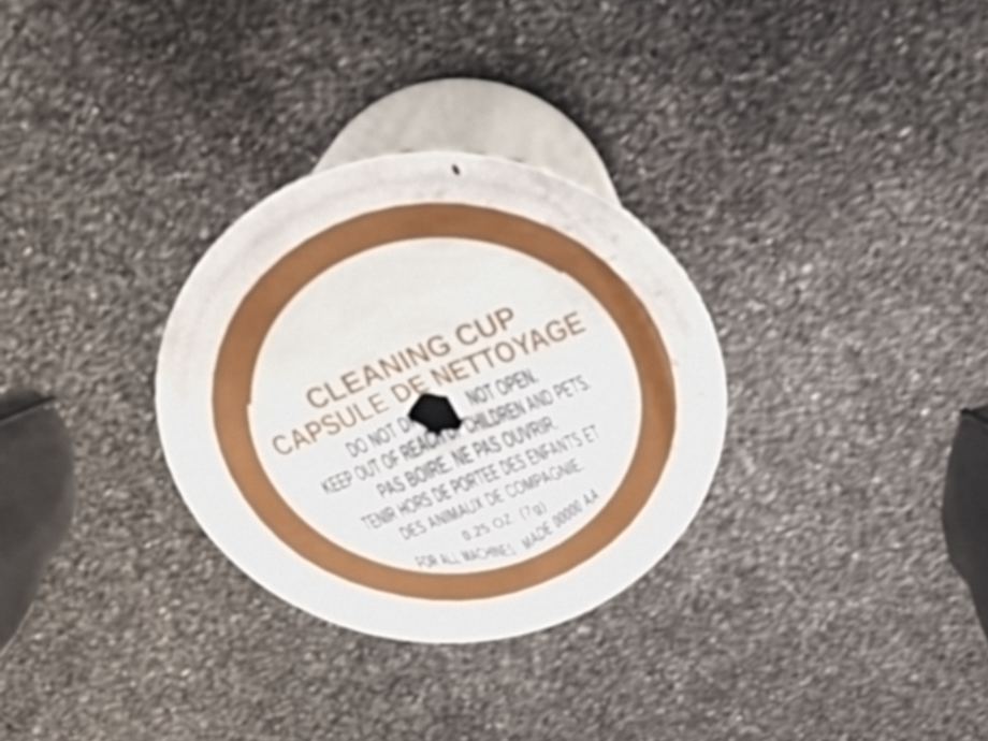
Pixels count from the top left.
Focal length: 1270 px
how far do the fingers have to go forward to get to the white coffee capsule
Answer: 0.4 inches
How much should the claw move across and up or down to aim at the white coffee capsule?
Answer: left by 0.4 inches, then down by 0.3 inches
Looking at the fingertips, which is closer: the spot at pixel x=251, y=702 or the spot at pixel x=309, y=71?
Answer: the spot at pixel x=309, y=71
how far away is the spot at pixel x=845, y=321 from the camera in this shot
Answer: 6.4 inches
For alignment with the spot at pixel x=845, y=321, what lateral step should the arm take?
Answer: right by 1.6 inches
